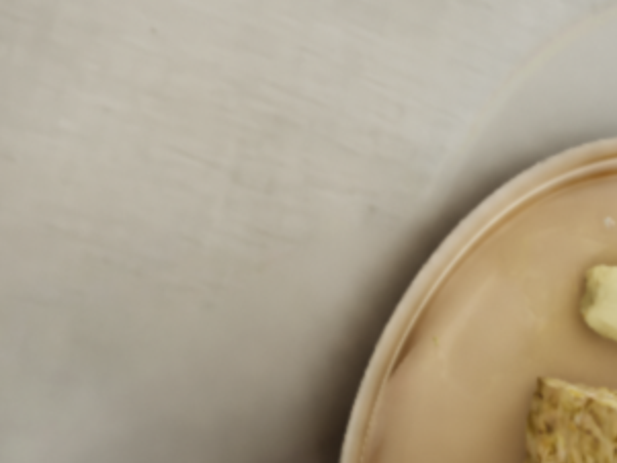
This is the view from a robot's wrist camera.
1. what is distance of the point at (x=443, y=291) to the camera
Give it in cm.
about 42.2 centimeters
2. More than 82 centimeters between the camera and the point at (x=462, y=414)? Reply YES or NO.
NO
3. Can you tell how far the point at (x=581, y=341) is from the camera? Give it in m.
about 0.450 meters
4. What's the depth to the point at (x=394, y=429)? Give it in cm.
about 41.8 centimeters
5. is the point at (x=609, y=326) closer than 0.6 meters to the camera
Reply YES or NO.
YES
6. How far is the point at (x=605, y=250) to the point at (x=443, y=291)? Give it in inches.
about 3.1 inches
